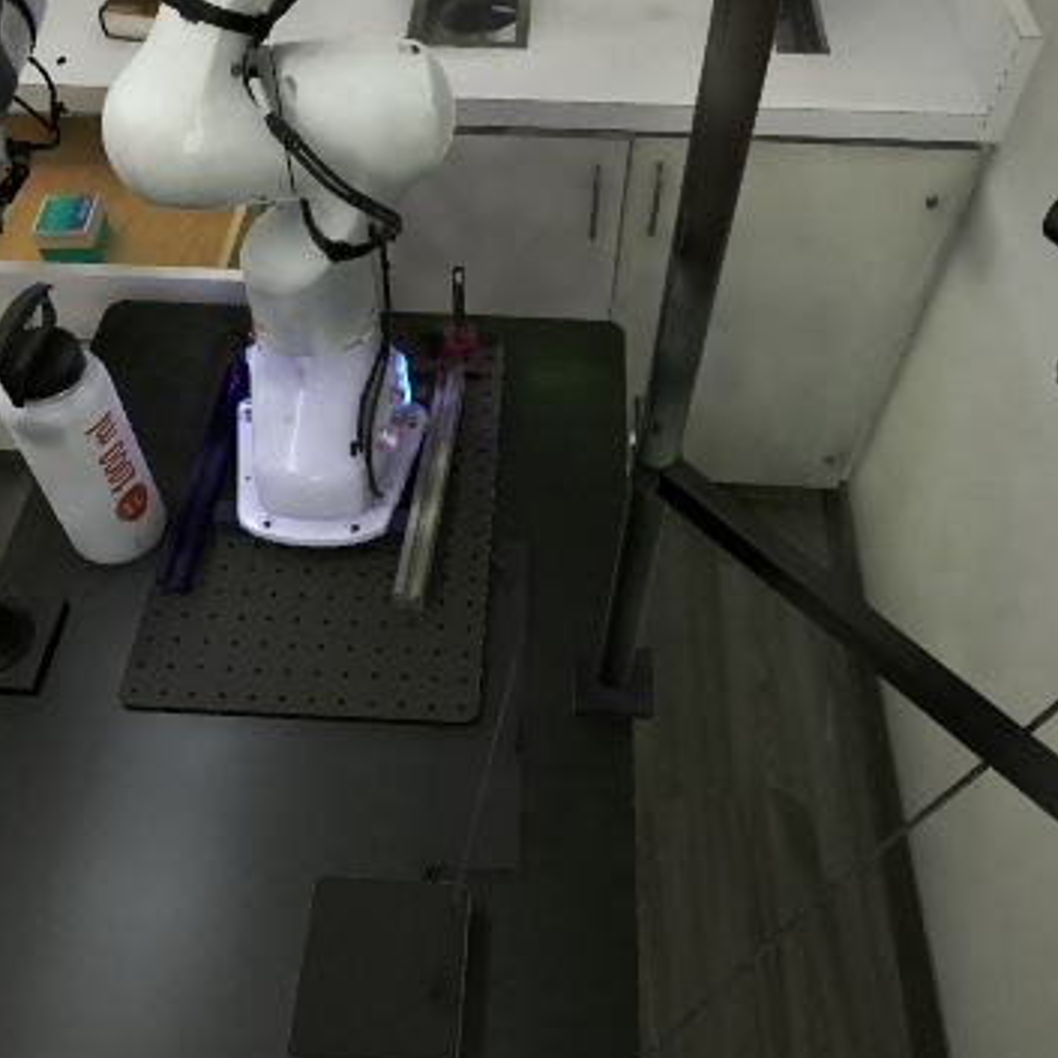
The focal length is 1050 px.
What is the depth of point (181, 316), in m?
1.19
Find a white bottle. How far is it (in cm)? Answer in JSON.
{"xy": [109, 529], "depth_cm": 93.8}
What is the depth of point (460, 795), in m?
0.84
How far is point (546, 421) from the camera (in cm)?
109.1
